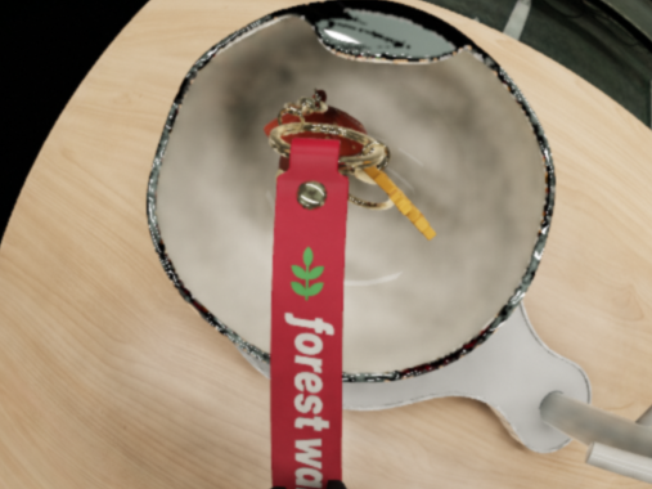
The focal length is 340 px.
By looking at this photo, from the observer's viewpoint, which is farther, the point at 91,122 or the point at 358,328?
the point at 91,122

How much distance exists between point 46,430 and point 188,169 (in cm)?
24.0

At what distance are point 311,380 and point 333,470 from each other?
2.1 centimetres

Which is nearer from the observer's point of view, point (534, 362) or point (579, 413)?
point (579, 413)

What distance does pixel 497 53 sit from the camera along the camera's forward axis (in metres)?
0.206

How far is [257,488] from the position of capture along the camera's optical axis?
156mm

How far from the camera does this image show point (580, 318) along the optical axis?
0.536 ft

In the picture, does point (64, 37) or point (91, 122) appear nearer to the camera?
point (91, 122)

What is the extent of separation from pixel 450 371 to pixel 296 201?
0.419 feet

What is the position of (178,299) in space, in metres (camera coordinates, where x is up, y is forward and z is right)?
(-0.031, 0.182, -0.087)

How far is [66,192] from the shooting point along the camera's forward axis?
0.673 feet

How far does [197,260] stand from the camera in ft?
0.411

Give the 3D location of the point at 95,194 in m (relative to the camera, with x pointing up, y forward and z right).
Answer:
(0.038, 0.202, -0.166)

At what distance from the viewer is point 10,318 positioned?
0.188 m

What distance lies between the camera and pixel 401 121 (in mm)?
152

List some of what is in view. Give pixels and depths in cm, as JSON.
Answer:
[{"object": "white stand", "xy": [535, 417], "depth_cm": 14.2}, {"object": "red strap keychain", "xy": [309, 169], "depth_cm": 7.1}]

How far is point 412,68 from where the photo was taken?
126 millimetres

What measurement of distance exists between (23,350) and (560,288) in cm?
39.1
